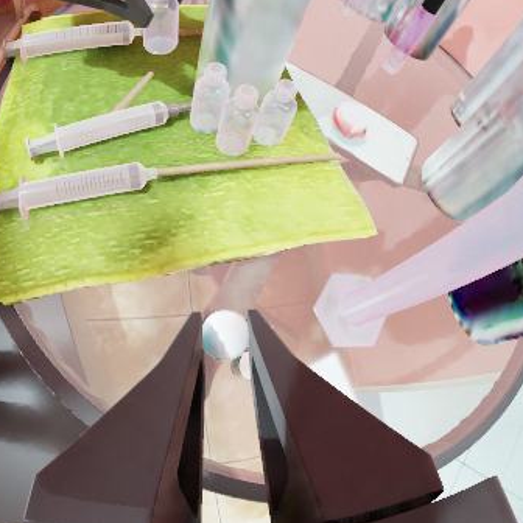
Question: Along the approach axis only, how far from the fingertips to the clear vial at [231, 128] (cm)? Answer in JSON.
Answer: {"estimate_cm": 12.9}

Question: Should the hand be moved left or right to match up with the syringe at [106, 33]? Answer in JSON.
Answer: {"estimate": "left"}

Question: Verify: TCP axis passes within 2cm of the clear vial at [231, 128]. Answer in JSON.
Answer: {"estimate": false}

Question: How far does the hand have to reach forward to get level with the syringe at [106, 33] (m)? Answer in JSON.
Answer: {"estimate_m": 0.217}

